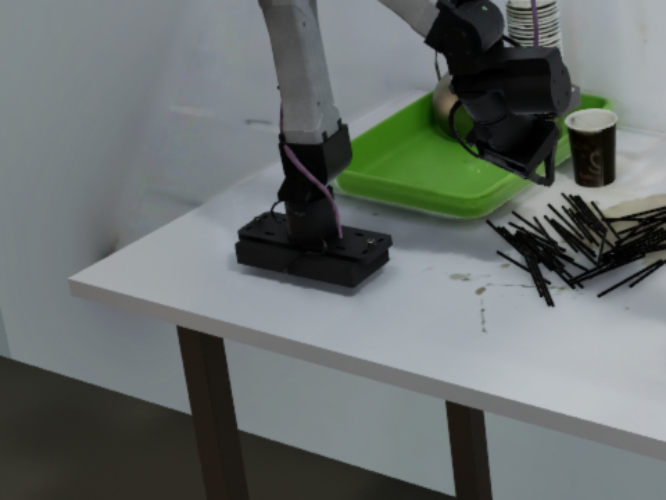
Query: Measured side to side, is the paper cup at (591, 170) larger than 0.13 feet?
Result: yes
